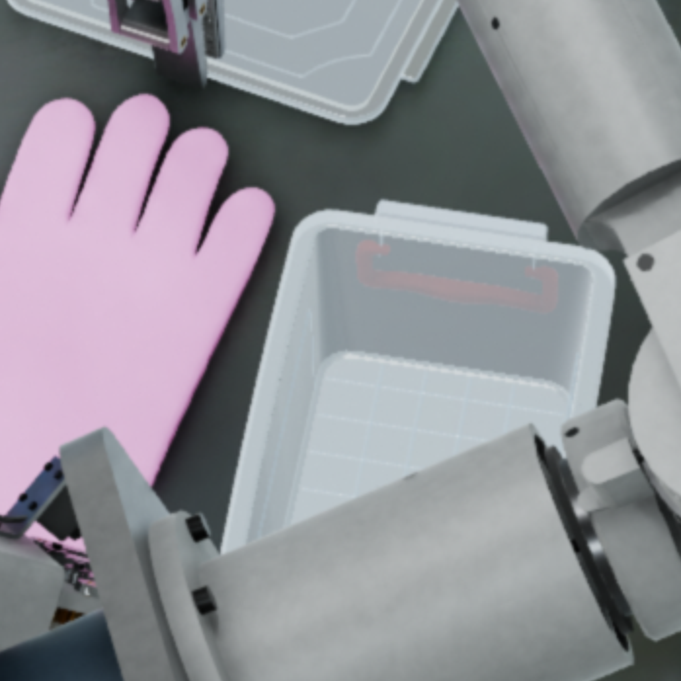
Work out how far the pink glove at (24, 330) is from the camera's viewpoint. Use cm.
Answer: 221 centimetres
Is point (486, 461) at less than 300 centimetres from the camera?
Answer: yes
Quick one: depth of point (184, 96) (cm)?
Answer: 230 centimetres
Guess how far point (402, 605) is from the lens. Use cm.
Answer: 153 centimetres
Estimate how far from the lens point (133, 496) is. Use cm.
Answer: 157 centimetres
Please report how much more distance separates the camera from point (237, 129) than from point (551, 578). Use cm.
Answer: 76 centimetres
